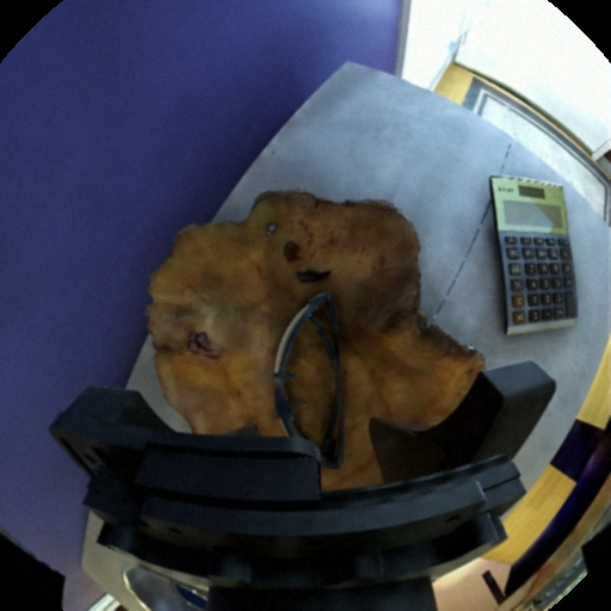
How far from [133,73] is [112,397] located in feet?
0.65

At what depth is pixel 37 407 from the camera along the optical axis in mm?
151

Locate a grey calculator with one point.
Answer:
(551, 290)

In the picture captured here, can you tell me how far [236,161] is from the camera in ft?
0.87

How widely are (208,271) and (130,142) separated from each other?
123 millimetres

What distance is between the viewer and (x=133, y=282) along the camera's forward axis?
0.23 m

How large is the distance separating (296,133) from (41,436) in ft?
1.39

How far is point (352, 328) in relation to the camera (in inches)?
7.71

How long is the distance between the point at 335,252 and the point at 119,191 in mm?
174

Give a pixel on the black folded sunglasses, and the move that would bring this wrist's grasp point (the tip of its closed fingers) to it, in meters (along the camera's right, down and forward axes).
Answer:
(283,353), offset (-0.019, -0.043, 0.017)

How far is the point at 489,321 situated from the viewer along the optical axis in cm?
19.6

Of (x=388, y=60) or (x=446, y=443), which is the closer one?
(x=446, y=443)

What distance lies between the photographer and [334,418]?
18.9cm

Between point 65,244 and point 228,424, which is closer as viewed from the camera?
point 65,244

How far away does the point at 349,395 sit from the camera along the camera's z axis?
203 mm

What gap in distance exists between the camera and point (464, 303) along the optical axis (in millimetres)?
201

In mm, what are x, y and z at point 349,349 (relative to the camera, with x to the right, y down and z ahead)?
(33, 33, 200)

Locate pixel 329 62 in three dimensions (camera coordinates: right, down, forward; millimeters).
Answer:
(35, -344, 269)

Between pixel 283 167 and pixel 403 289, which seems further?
pixel 283 167
